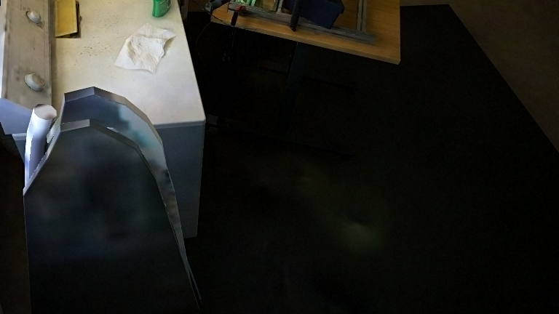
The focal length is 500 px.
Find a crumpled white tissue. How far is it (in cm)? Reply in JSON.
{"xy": [146, 55], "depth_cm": 192.7}
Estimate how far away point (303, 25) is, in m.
2.348
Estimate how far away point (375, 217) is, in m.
2.826
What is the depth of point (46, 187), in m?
1.240
